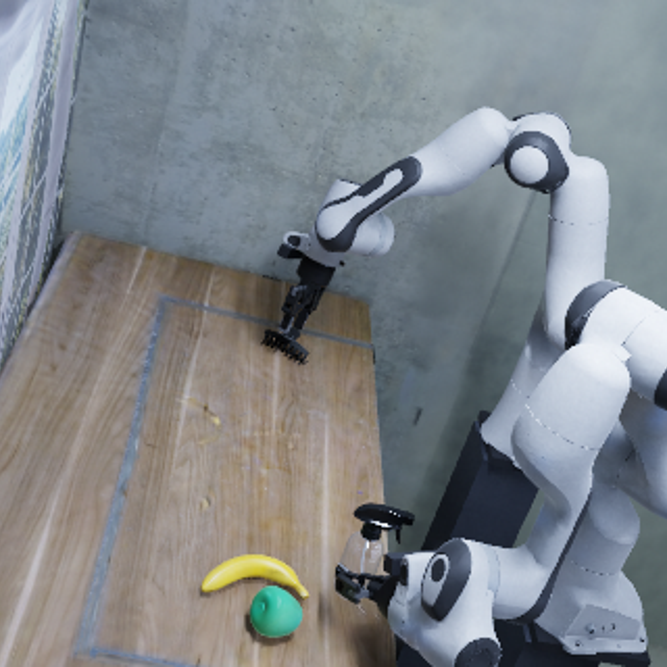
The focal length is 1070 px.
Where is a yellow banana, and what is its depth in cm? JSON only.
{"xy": [215, 582], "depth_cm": 164.5}
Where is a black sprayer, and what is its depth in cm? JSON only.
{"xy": [384, 520], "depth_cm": 166.3}
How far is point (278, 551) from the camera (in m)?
1.78
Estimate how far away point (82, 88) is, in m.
2.40
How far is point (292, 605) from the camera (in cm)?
159.8
